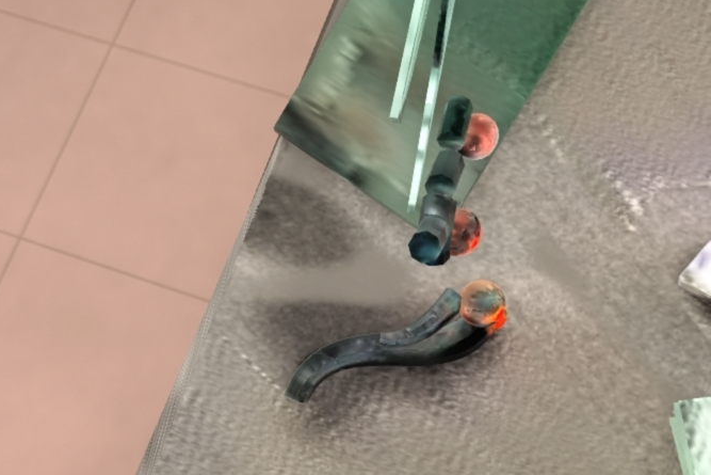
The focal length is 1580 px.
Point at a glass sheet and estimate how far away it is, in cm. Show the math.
Position in the image: (457, 86)
Edges: (332, 27), (517, 115)
Apparent size = sqrt((517 - 332)^2 + (115 - 27)^2) = 205 px
Actual size: about 15.9 cm
Distance from the camera = focal length * actual size / apparent size = 1580 * 15.9 / 205 = 122.5 cm
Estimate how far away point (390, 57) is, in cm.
119.8
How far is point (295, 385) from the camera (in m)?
1.10
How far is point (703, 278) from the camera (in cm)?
110.6
